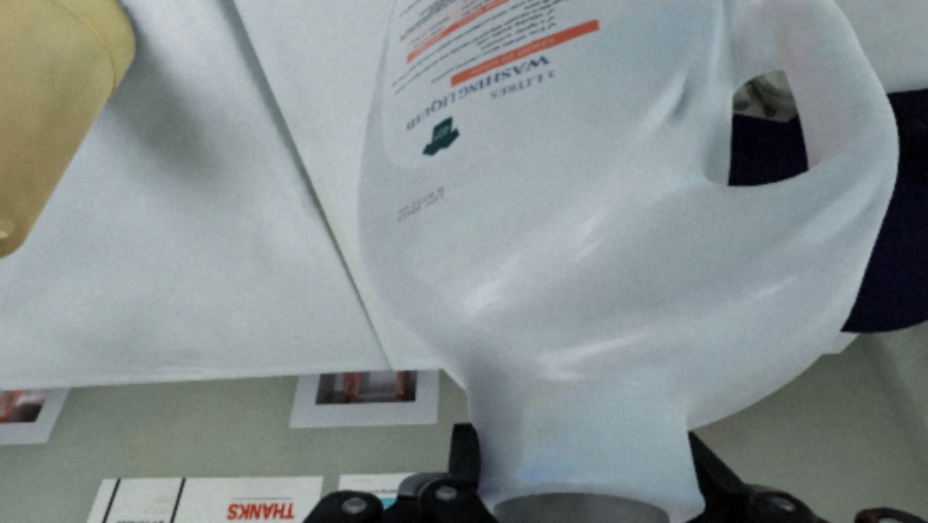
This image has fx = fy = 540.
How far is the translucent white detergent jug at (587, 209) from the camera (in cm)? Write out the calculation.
True size ≈ 16.1 cm
Endpoints: (388, 313), (869, 63)
Size in pixels = √((869 - 388)² + (313 - 63)²) = 542 px
Distance = focal length · true size / size in pixels = 540 · 16.1 / 542 = 16.0 cm
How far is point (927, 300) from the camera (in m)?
0.383
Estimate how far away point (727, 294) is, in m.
0.122
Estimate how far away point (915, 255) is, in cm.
36.5
